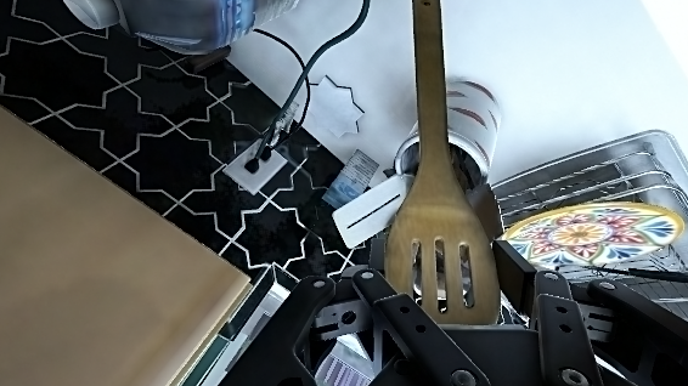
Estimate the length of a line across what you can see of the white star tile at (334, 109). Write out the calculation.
Physical size: about 11.9 cm
Edges: (320, 82), (347, 132)
Size in the image = sqrt((347 - 320)^2 + (132 - 82)^2) = 57 px
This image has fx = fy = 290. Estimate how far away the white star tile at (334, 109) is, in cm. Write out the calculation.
Depth = focal length * physical size / size in the image = 290 * 11.9 / 57 = 60.5 cm
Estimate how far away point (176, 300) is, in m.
0.208
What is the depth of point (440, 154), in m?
0.186
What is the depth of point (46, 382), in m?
0.161
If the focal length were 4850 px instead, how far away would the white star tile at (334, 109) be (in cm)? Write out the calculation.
Depth = focal length * physical size / size in the image = 4850 * 11.9 / 57 = 1012.5 cm
